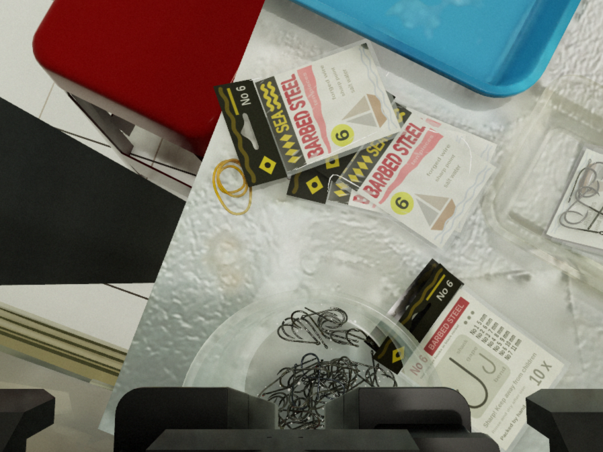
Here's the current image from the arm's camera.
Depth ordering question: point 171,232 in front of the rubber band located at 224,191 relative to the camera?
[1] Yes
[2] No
2
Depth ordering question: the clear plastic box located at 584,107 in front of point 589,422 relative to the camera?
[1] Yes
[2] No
2
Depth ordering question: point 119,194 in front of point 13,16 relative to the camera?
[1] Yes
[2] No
1
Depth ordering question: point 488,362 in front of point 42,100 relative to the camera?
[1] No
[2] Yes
2
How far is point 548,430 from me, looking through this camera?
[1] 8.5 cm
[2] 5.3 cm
1
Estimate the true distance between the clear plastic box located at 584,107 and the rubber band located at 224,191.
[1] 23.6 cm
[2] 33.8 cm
1
